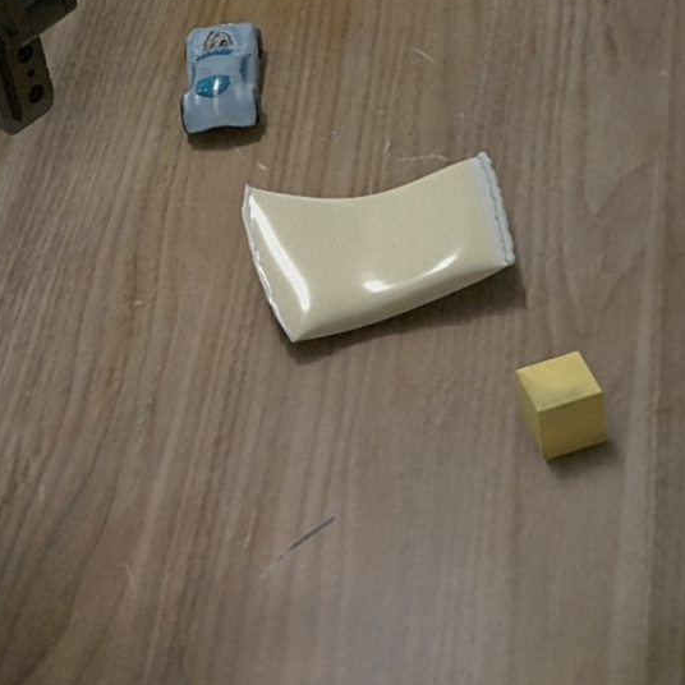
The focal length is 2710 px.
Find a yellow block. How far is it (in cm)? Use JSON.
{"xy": [578, 409], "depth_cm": 97.9}
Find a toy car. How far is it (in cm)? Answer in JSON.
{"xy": [238, 61], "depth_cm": 117.6}
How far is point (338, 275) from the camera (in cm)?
106.1
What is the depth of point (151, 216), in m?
1.14
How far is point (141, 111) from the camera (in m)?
1.20
